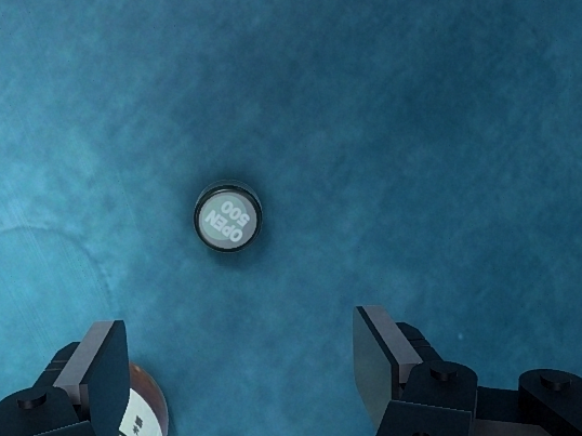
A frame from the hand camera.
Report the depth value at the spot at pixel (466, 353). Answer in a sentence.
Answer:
The spot at pixel (466, 353) sits 29.9 cm from the camera.
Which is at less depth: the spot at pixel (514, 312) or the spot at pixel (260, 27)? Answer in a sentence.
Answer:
Checking the spot at pixel (514, 312) against the spot at pixel (260, 27), the one with less depth is the spot at pixel (260, 27).
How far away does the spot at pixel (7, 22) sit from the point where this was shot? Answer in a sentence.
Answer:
Along the camera's viewing axis, the spot at pixel (7, 22) is 24.6 cm out.
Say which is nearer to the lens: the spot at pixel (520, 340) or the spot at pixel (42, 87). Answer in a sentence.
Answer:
Measured from the camera, the closer of the spot at pixel (520, 340) and the spot at pixel (42, 87) is the spot at pixel (42, 87).
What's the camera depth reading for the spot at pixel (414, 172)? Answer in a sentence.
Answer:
The depth of the spot at pixel (414, 172) is 27.7 cm.
